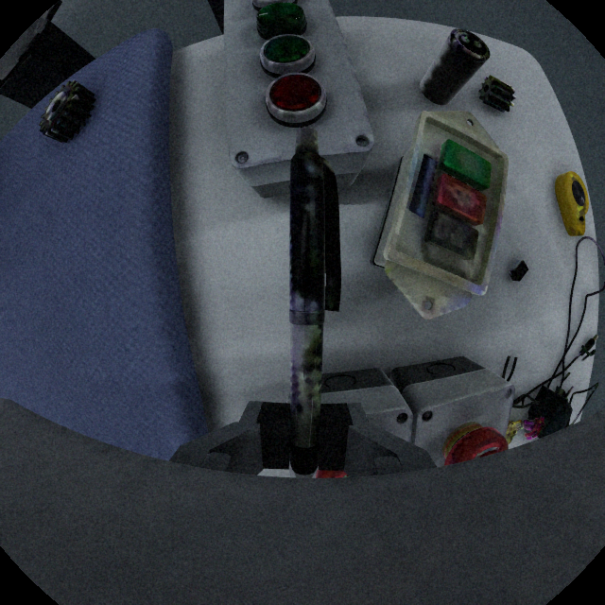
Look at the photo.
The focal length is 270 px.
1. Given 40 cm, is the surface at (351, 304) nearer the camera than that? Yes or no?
Yes.
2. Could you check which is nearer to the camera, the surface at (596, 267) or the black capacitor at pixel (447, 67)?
The black capacitor at pixel (447, 67).
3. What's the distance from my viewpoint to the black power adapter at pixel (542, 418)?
16.4 cm.
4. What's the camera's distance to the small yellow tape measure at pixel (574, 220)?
14.9 cm.
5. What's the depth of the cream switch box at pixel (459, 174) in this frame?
10.2 cm.
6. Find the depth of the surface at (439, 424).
12.6 cm.
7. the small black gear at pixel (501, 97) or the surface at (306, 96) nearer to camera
The surface at (306, 96).
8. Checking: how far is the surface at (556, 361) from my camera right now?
18.4 cm.
